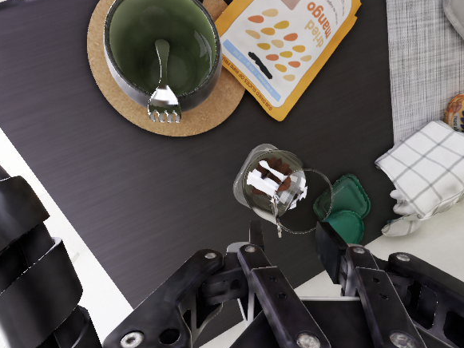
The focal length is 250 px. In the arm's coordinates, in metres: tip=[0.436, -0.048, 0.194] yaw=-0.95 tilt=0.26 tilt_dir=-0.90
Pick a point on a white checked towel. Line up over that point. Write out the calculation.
White checked towel: at (431, 187)
Spot straight below the gripper: (228, 173)
Offset right in the picture ≈ 0.302 m
Offset up in the picture ≈ -0.012 m
Picture right, in the arm's axes = (cos(yaw), sin(yaw)) = (cos(-0.95), sin(-0.95)) = (0.582, -0.813)
Picture up, in the arm's axes = (-sin(yaw), cos(yaw)) = (0.813, 0.582)
Move = offset right × picture right + offset up × picture up = 0.302 × (0.582, -0.813) + (-0.012) × (0.813, 0.582) = (0.166, -0.253) m
New position = tip + move = (0.436, -0.048) + (0.166, -0.253) = (0.602, -0.301) m
Distance to move = √(0.166² + (-0.253)²) = 0.303 m
Lined up before moving (within 0.02 m)? 0.303 ≥ 0.02, so no
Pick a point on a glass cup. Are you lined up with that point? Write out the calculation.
Glass cup: at (312, 201)
Spot straight below the gripper: (228, 173)
Offset right in the picture ≈ 0.091 m
Offset up in the picture ≈ -0.021 m
Picture right, in the arm's axes = (cos(yaw), sin(yaw)) = (cos(-0.95), sin(-0.95)) = (0.582, -0.813)
Picture up, in the arm's axes = (-sin(yaw), cos(yaw)) = (0.813, 0.582)
Move = offset right × picture right + offset up × picture up = 0.091 × (0.582, -0.813) + (-0.021) × (0.813, 0.582) = (0.036, -0.086) m
New position = tip + move = (0.436, -0.048) + (0.036, -0.086) = (0.472, -0.134) m
Distance to move = √(0.036² + (-0.086)²) = 0.093 m
Lined up (within 0.02 m)? 0.093 ≥ 0.02, so no
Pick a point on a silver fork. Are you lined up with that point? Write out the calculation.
Silver fork: at (159, 100)
Spot straight below the gripper: (228, 173)
Offset right in the picture ≈ -0.082 m
Offset up in the picture ≈ 0.086 m
Picture right, in the arm's axes = (cos(yaw), sin(yaw)) = (cos(-0.95), sin(-0.95)) = (0.582, -0.813)
Picture up, in the arm's axes = (-sin(yaw), cos(yaw)) = (0.813, 0.582)
Move = offset right × picture right + offset up × picture up = -0.082 × (0.582, -0.813) + 0.086 × (0.813, 0.582) = (0.022, 0.117) m
New position = tip + move = (0.436, -0.048) + (0.022, 0.117) = (0.458, 0.069) m
Distance to move = √(0.022² + 0.117²) = 0.119 m
Lined up (within 0.02 m)? 0.119 ≥ 0.02, so no
